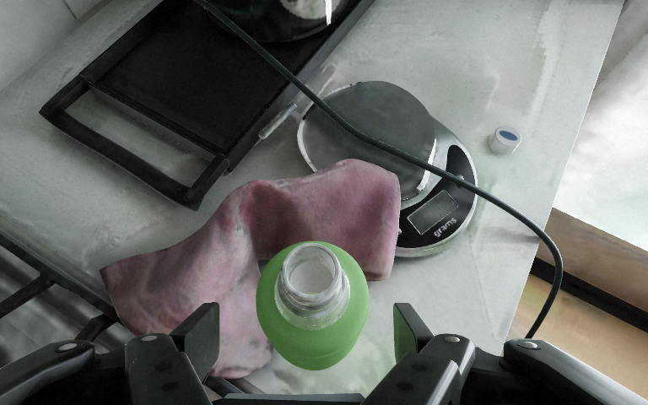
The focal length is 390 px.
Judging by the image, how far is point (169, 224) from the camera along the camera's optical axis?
1.307ft

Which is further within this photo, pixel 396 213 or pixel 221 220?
pixel 396 213

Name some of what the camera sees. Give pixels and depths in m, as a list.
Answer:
- green bottle (332, 288): 0.168 m
- small light grey cylinder (502, 143): 0.426 m
- black griddle tray (183, 64): 0.471 m

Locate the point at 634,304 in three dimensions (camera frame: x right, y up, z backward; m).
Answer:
(0.962, -0.316, -1.198)

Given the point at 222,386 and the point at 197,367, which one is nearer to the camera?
the point at 197,367

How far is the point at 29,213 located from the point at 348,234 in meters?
0.333

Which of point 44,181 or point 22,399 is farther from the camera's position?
point 44,181

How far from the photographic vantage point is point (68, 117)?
427mm

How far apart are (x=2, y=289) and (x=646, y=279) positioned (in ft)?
4.626

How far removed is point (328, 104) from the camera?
0.427m

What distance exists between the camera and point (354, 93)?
1.419 feet

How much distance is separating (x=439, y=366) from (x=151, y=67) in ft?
1.628

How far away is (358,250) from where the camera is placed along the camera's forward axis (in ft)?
1.165

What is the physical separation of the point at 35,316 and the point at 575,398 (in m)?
0.462

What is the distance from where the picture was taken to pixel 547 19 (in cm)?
53.8

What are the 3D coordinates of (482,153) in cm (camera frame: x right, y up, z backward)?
(18.0, 5.5, -44.0)

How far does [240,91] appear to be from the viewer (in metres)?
0.452

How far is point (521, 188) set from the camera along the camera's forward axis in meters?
0.421
